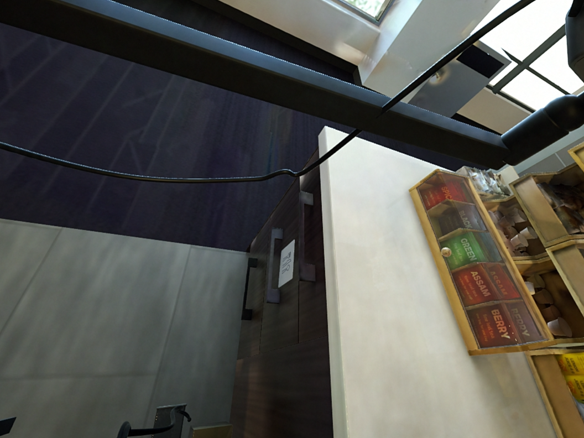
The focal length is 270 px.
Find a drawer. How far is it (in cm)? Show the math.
Pixel: (280, 254)
Edge pixels: (278, 348), (291, 185)
Span in pixels = √((291 − 278)² + (348 − 185)²) = 164 px
Real span ≈ 44.2 cm
Distance = focal length × real span ÷ span in pixels = 270 × 44.2 ÷ 164 = 72.8 cm
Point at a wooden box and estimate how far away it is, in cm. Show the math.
Pixel: (450, 229)
Edge pixels: (443, 285), (508, 250)
Span in pixels = √((508 − 443)² + (285 − 250)²) = 74 px
Real span ≈ 15.1 cm
Distance = focal length × real span ÷ span in pixels = 270 × 15.1 ÷ 74 = 55.1 cm
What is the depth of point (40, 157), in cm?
19.8
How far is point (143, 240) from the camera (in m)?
1.117
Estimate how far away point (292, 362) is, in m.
0.553
